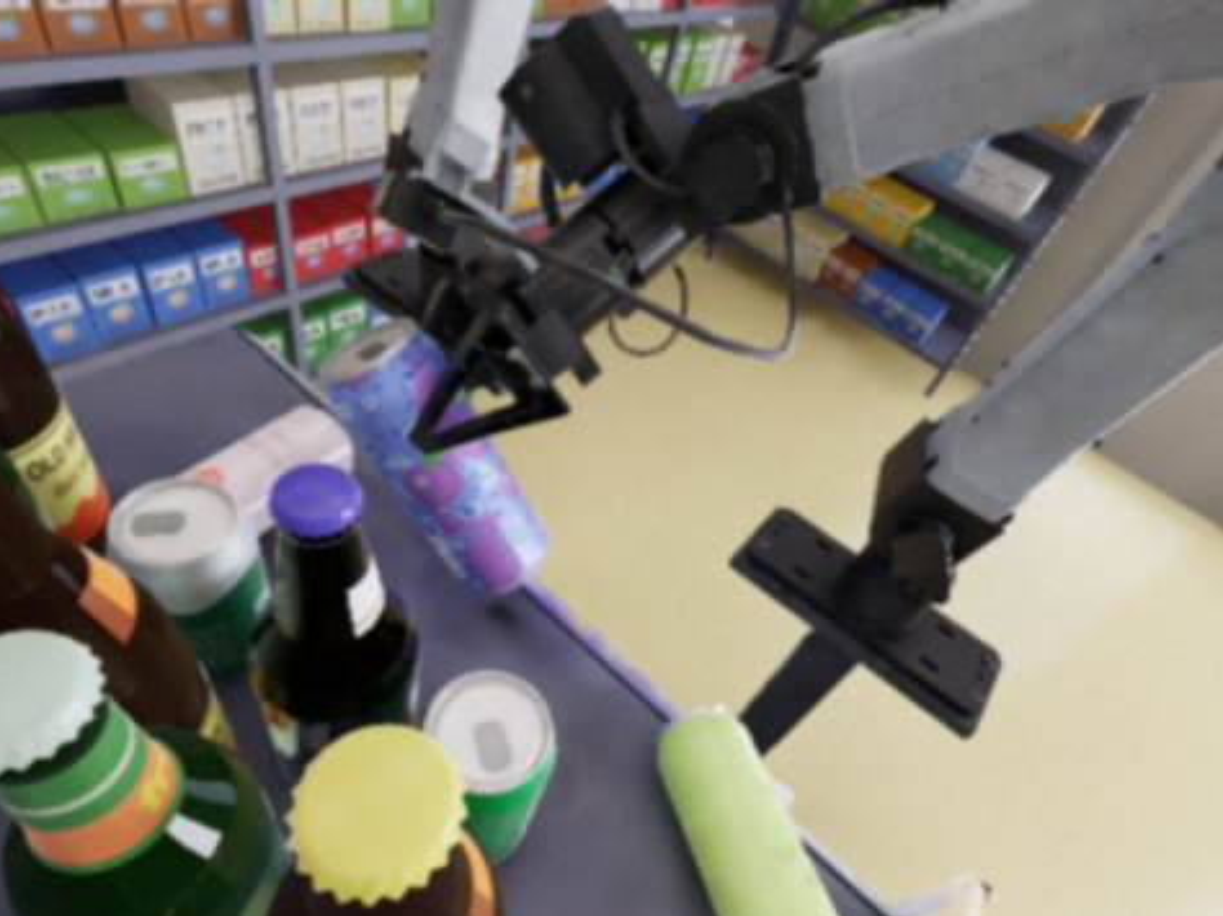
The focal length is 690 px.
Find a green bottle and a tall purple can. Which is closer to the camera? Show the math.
Green bottle: at (107, 845), depth ≈ 17.6 cm
Tall purple can: at (367, 378), depth ≈ 34.6 cm
Depths: 17.6 < 34.6
Answer: green bottle
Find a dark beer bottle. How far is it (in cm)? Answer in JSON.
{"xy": [339, 610], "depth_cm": 26.4}
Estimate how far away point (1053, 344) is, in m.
0.358
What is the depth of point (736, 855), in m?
0.363
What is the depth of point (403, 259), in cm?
68.9
